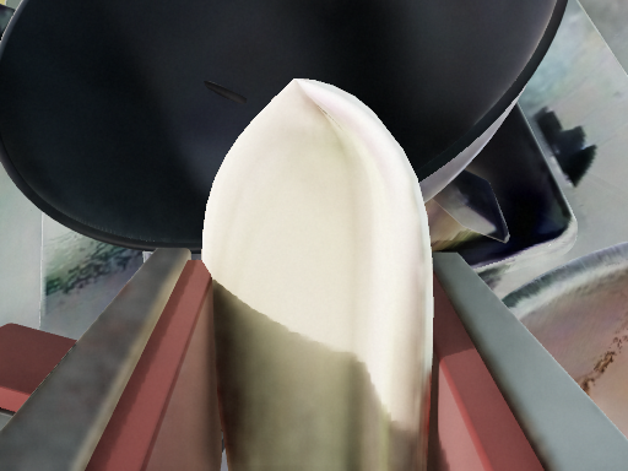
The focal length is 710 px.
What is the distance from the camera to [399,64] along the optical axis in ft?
1.540

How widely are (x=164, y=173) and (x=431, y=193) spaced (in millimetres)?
201

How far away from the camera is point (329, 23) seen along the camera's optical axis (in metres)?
0.505

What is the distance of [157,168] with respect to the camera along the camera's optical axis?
0.461 meters

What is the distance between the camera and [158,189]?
447 mm

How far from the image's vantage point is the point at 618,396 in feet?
1.108

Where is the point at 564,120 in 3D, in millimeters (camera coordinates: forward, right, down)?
(486, 172, -79)

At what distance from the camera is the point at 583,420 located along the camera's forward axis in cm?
4.1

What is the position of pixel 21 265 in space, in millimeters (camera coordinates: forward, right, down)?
(551, -227, 23)

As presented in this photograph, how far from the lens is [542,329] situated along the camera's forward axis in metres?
0.305

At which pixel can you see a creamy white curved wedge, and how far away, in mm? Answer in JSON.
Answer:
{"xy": [301, 336], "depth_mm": 59}

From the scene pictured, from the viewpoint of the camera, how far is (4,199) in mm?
595

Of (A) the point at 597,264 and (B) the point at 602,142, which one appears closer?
(A) the point at 597,264

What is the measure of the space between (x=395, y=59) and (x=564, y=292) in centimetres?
23.0

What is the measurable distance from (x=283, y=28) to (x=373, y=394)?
48.9 centimetres

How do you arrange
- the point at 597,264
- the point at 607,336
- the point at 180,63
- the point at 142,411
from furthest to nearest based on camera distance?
the point at 180,63
the point at 607,336
the point at 597,264
the point at 142,411

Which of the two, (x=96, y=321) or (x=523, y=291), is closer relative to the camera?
(x=96, y=321)

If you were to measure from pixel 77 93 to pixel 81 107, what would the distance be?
0.010m
